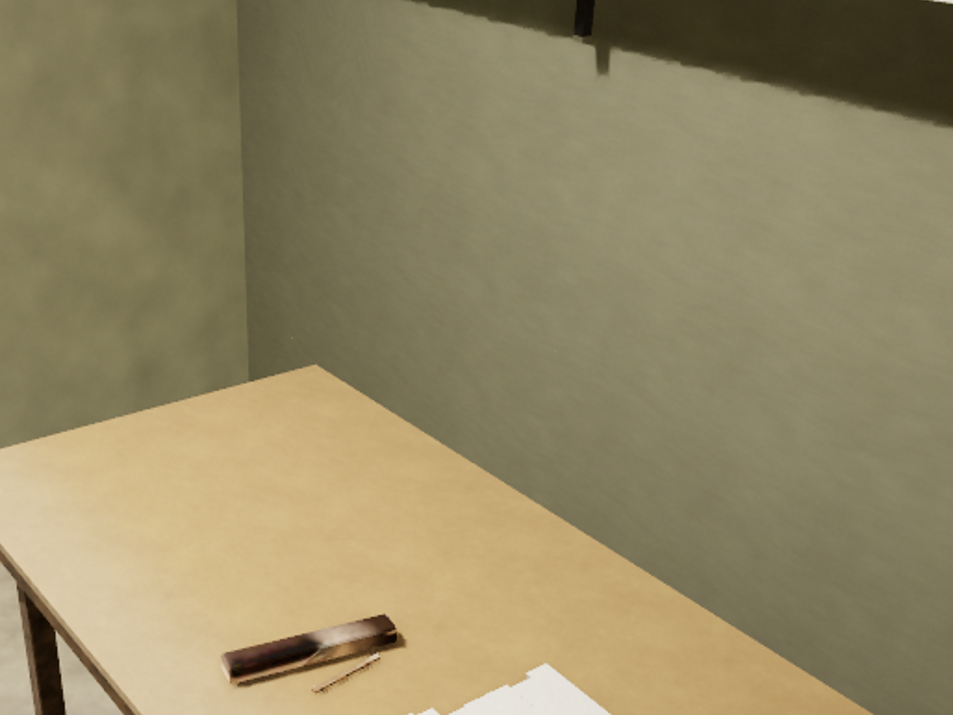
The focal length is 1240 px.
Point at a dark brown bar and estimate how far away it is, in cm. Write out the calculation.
Position in the image: (314, 643)
Edge pixels: (222, 669), (396, 626)
Apparent size = √((396 - 222)² + (669 - 626)²) = 179 px
Physical size ≈ 28.2 cm
Depth = focal length × physical size / apparent size = 1240 × 28.2 / 179 = 195.4 cm
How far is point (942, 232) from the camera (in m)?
2.203
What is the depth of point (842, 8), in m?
2.247
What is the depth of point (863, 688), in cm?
262.4
